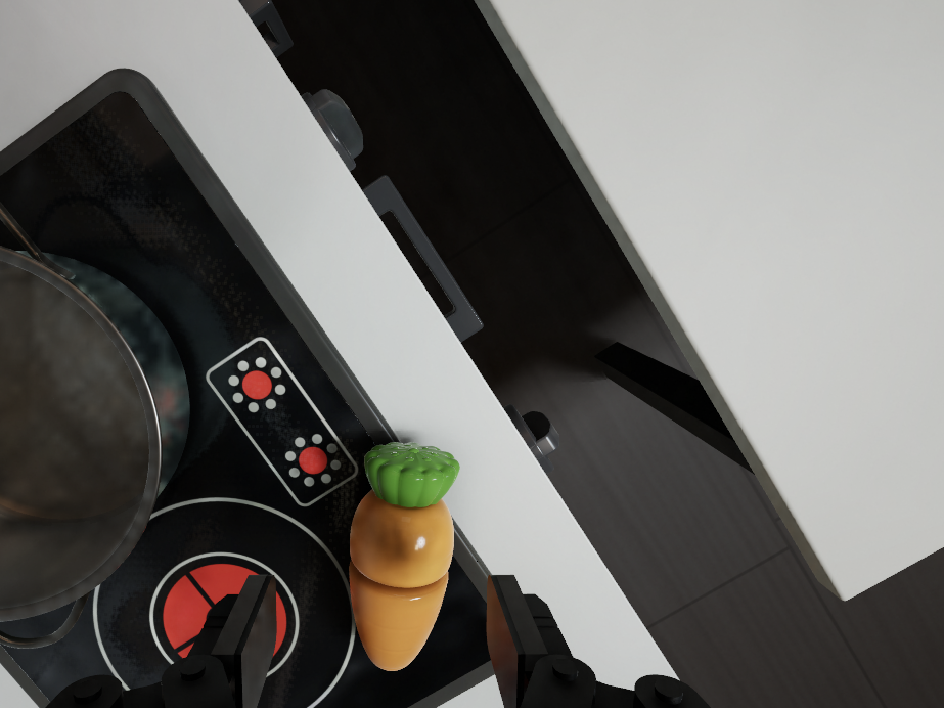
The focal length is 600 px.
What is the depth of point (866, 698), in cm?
88.4
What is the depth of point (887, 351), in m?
0.347
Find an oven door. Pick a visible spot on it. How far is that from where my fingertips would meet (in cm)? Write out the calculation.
Where the fingertips would meet: at (381, 611), depth ≈ 16.5 cm
Oven door: at (380, 189), depth ≈ 38.3 cm
Ahead = object depth - fingertip depth = 38.3 - 16.5 = 21.8 cm
Right of the fingertips ≈ -0.3 cm
Down from the fingertips ≈ -17.2 cm
Total distance = √(ahead² + right² + down²) = √(21.8² + (-0.3)² + (-17.2)²) = 27.8 cm
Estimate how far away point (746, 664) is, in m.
0.875
